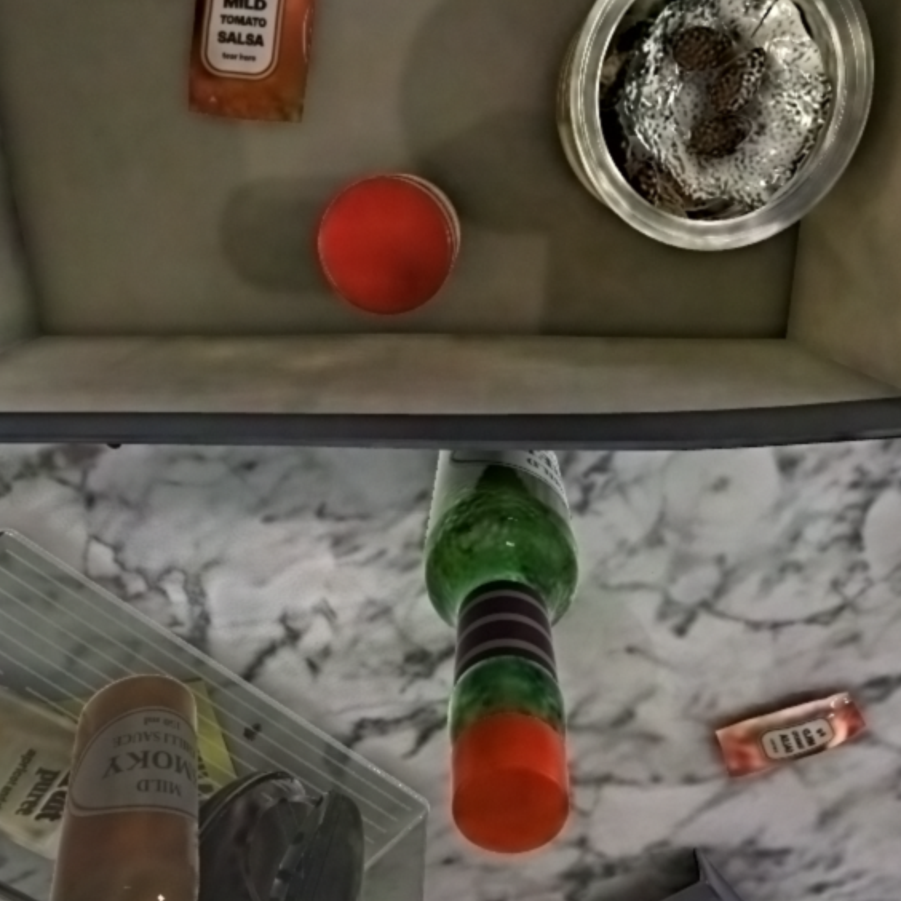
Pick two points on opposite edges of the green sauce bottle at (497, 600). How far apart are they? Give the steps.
Physical size ≈ 4.2 cm
Edges: (429, 600), (571, 600)
Size in the image = 571 - 429 = 142 px
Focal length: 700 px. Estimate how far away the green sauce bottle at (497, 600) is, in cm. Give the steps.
Depth = focal length * physical size / size in the image = 700 * 4.2 / 142 = 20.7 cm
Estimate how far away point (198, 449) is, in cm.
30.2
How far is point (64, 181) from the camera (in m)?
0.27
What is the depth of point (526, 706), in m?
0.15
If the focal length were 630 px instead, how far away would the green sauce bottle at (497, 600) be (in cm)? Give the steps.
Depth = focal length * physical size / size in the image = 630 * 4.2 / 142 = 18.6 cm
